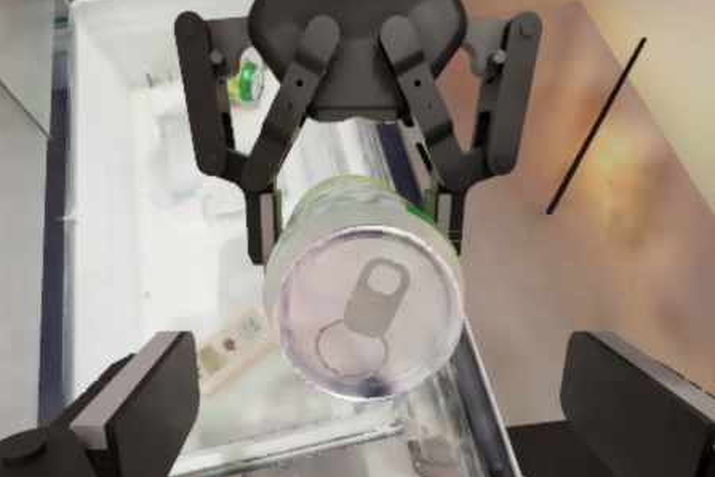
You point straight at the green drink can at (371, 261) after moving 0 centimetres left and 2 centimetres up.
With the gripper as reference, the point at (413, 359) sits to the right.
The point at (354, 237) lies roughly 3 centimetres from the fingertips.
Looking down the gripper's axis, the fingertips are behind the green drink can at (371, 261) by 2 centimetres.
The scene depth at the point at (413, 359) is 13 centimetres.
